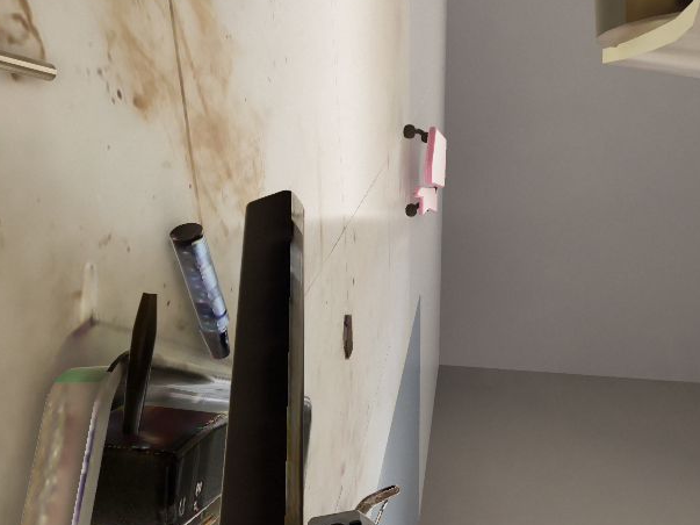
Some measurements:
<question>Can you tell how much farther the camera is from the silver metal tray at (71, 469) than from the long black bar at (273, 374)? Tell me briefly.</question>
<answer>Around 4.9 centimetres deeper.</answer>
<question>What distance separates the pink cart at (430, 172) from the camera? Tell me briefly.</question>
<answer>Looks like 189.7 centimetres.</answer>
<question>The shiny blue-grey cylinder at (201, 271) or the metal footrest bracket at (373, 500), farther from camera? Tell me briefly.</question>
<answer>Probably the metal footrest bracket.</answer>
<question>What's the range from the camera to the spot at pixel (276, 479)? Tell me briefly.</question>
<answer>Roughly 26.7 centimetres from the viewpoint.</answer>
